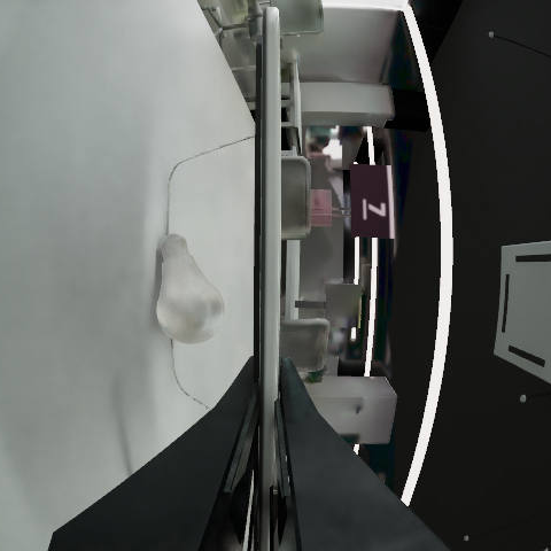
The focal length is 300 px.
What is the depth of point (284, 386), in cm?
7.6
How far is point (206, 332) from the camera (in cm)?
26.1
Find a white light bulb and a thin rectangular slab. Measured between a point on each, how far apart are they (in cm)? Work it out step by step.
White light bulb: pixel (193, 317), depth ≈ 25.1 cm
Thin rectangular slab: pixel (264, 342), depth ≈ 6.7 cm
Difference across the image ≈ 6.1 cm
Depth difference = 25.1 − 6.7 = 18.4 cm
Distance = √(difference across the image² + depth difference²) = √(6.1² + 18.4²) = 19.4 cm
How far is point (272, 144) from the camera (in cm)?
6.2
